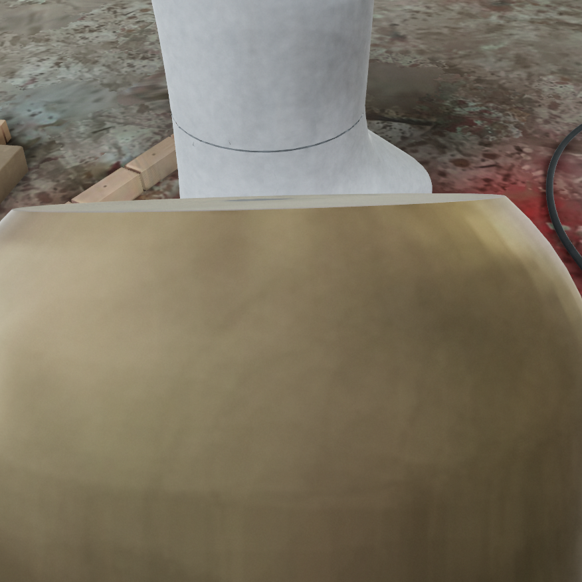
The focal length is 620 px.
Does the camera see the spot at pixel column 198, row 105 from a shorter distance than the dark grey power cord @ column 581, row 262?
yes
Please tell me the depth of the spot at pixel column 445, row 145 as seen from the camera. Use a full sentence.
The z-distance from the camera to the spot at pixel column 445, row 145 is 24.1 in.
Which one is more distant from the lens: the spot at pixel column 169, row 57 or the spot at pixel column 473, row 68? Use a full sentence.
Comparing the spot at pixel column 473, row 68 and the spot at pixel column 169, row 57, the more distant object is the spot at pixel column 473, row 68.
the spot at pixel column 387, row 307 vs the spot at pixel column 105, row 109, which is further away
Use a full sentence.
Of the spot at pixel column 387, row 307 and the spot at pixel column 105, row 109, the one farther from the camera is the spot at pixel column 105, row 109.
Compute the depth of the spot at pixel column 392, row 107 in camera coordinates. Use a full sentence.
The distance between the lens and the spot at pixel column 392, row 107 is 26.4 in.
